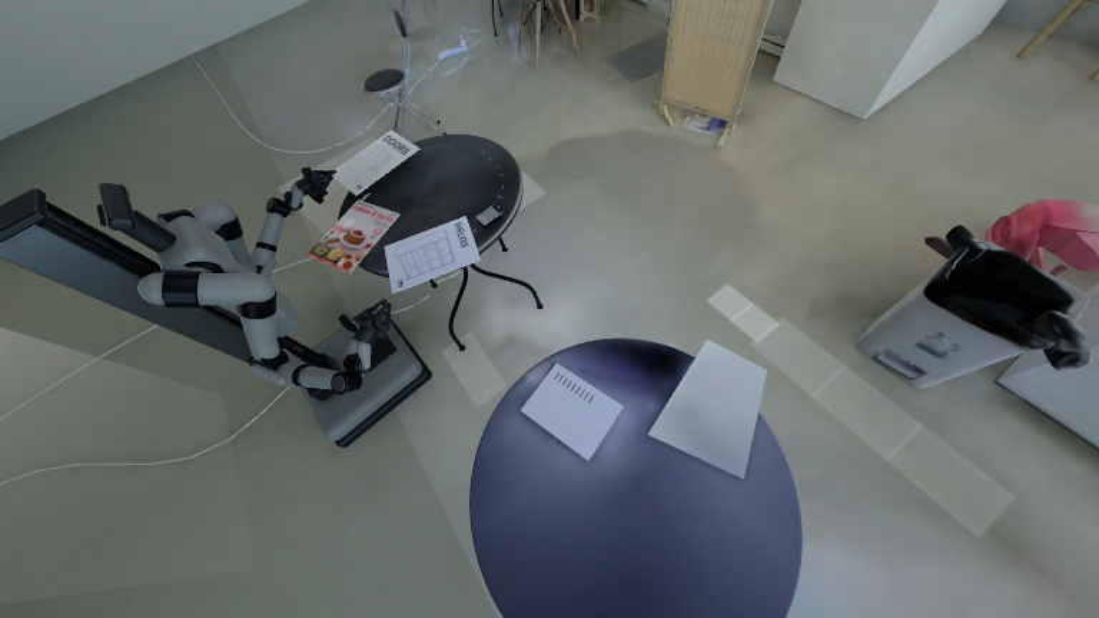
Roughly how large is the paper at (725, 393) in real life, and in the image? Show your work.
Actual size ≈ 26.9 cm
Opposite edges: (695, 457), (742, 357)
Size in pixels = √((742 − 695)² + (457 − 357)²) = 110 px
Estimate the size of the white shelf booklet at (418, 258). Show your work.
Actual size ≈ 29.5 cm
Opposite edges: (388, 270), (473, 237)
Size in pixels = √((473 − 388)² + (270 − 237)²) = 91 px
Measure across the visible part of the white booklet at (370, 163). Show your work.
Actual size ≈ 29.9 cm
Opposite edges: (343, 184), (405, 138)
Size in pixels = √((405 − 343)² + (184 − 138)²) = 77 px
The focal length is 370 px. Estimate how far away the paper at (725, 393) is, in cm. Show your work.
Distance = focal length × actual size ÷ size in pixels = 370 × 26.9 ÷ 110 = 90.5 cm
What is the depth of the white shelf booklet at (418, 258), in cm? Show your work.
Distance = focal length × actual size ÷ size in pixels = 370 × 29.5 ÷ 91 = 119.9 cm
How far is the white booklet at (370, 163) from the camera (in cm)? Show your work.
Distance = focal length × actual size ÷ size in pixels = 370 × 29.9 ÷ 77 = 143.7 cm
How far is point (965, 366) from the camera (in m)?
1.254
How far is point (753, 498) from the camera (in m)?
0.765
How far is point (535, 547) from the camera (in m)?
0.779
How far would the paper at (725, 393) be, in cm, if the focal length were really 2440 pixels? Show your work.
Distance = focal length × actual size ÷ size in pixels = 2440 × 26.9 ÷ 110 = 596.7 cm
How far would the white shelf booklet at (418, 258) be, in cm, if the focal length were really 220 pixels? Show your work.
Distance = focal length × actual size ÷ size in pixels = 220 × 29.5 ÷ 91 = 71.3 cm
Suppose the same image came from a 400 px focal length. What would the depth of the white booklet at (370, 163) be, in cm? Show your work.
Distance = focal length × actual size ÷ size in pixels = 400 × 29.9 ÷ 77 = 155.3 cm
